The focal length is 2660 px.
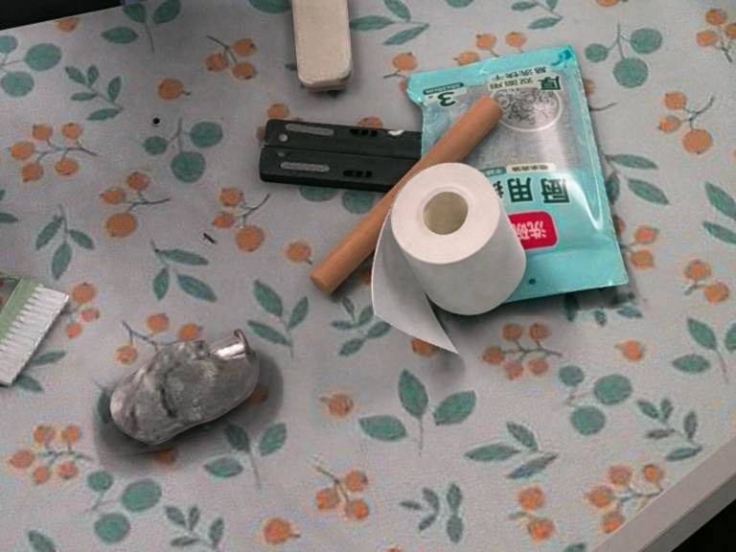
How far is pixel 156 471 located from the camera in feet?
7.685

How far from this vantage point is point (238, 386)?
2.349 metres

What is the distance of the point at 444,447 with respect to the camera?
2344 millimetres

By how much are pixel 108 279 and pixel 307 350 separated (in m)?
0.198

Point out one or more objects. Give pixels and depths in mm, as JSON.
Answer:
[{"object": "brown wooden stick", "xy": [474, 129], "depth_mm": 2444}, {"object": "white toilet paper roll", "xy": [468, 256], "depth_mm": 2293}, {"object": "green brush", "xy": [24, 331], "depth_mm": 2397}]

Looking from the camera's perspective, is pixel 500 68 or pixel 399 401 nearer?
pixel 399 401

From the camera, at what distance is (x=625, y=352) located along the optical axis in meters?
2.384

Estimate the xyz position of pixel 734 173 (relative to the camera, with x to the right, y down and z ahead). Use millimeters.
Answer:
(341, -95, 2471)

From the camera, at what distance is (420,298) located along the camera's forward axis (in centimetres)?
238.7

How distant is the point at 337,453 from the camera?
7.692 ft

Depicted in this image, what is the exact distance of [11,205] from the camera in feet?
8.138

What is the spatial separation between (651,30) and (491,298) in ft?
1.145

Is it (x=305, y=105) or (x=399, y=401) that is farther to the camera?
(x=305, y=105)

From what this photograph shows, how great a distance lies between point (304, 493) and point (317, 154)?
1.110ft

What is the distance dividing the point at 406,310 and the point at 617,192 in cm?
25.9

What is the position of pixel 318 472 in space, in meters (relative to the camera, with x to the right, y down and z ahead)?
(-0.043, 0.173, 2.336)

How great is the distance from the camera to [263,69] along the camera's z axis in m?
2.545
